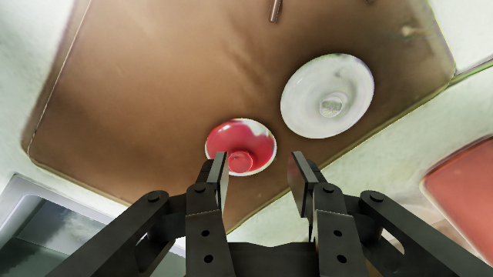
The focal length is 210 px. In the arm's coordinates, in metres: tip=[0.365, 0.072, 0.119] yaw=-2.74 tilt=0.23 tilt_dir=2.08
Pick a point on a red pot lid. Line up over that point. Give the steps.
Red pot lid: at (242, 138)
Going straight down, the gripper lands at: (251, 103)
Error right in the image ≈ -0.010 m
Error up in the image ≈ -0.033 m
Image right, in the arm's axes = (cos(yaw), sin(yaw)) = (cos(-2.74), sin(-2.74)) = (-0.920, -0.391)
Image up, in the arm's axes = (-sin(yaw), cos(yaw)) = (0.391, -0.920)
Move = error right * image right + error up * image up = -0.010 * (-0.920, -0.391) + (-0.033) * (0.391, -0.920) = (-0.004, 0.034) m
New position = tip + move = (0.365, 0.072) + (-0.004, 0.034) = (0.361, 0.106) m
Length of the move = sqrt((-0.004)^2 + 0.034^2) = 0.034 m
Lined up before the move (within 0.02 m)? 0.034 >= 0.02, so no
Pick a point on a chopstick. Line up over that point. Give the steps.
Chopstick: at (271, 17)
Going straight down, the gripper lands at: (251, 103)
Error right in the image ≈ 0.014 m
Error up in the image ≈ 0.076 m
Image right, in the arm's axes = (cos(yaw), sin(yaw)) = (cos(-2.74), sin(-2.74)) = (-0.920, -0.391)
Image up, in the arm's axes = (-sin(yaw), cos(yaw)) = (0.391, -0.920)
Move = error right * image right + error up * image up = 0.014 * (-0.920, -0.391) + 0.076 * (0.391, -0.920) = (0.017, -0.075) m
New position = tip + move = (0.365, 0.072) + (0.017, -0.075) = (0.382, -0.003) m
Length of the move = sqrt(0.017^2 + (-0.075)^2) = 0.077 m
Lined up before the move (within 0.02 m)? 0.077 >= 0.02, so no
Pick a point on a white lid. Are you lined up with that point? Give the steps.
White lid: at (350, 82)
Going straight down, the gripper lands at: (251, 103)
Error right in the image ≈ 0.088 m
Error up in the image ≈ 0.025 m
Image right, in the arm's axes = (cos(yaw), sin(yaw)) = (cos(-2.74), sin(-2.74)) = (-0.920, -0.391)
Image up, in the arm's axes = (-sin(yaw), cos(yaw)) = (0.391, -0.920)
Move = error right * image right + error up * image up = 0.088 * (-0.920, -0.391) + 0.025 * (0.391, -0.920) = (-0.071, -0.057) m
New position = tip + move = (0.365, 0.072) + (-0.071, -0.057) = (0.294, 0.015) m
Length of the move = sqrt((-0.071)^2 + (-0.057)^2) = 0.091 m
Lined up (within 0.02 m)? 0.091 >= 0.02, so no
